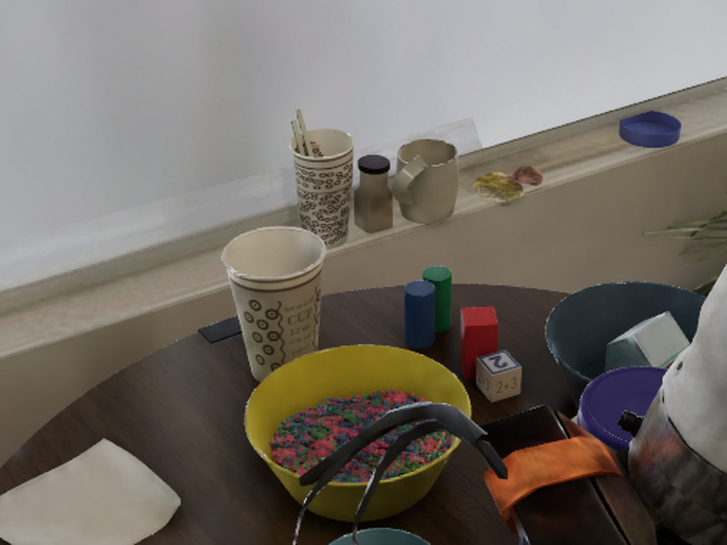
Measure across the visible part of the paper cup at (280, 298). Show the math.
True size ≈ 7.6 cm
Endpoints: (236, 311), (320, 288)
Apparent size = √((320 − 236)² + (311 − 288)²) = 87 px
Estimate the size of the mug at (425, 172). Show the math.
True size ≈ 12.9 cm
Endpoints: (425, 139), (425, 223)
Apparent size = 223 − 139 = 84 px
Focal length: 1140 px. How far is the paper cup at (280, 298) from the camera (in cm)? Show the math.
Depth = focal length × true size / apparent size = 1140 × 7.6 / 87 = 99.6 cm
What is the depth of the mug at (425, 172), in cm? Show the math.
Depth = focal length × true size / apparent size = 1140 × 12.9 / 84 = 175.1 cm
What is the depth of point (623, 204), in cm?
188.5
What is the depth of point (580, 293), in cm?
103.6
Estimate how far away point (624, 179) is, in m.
1.861
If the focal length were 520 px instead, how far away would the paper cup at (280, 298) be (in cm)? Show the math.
Depth = focal length × true size / apparent size = 520 × 7.6 / 87 = 45.4 cm
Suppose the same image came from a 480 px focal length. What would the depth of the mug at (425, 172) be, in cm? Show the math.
Depth = focal length × true size / apparent size = 480 × 12.9 / 84 = 73.7 cm
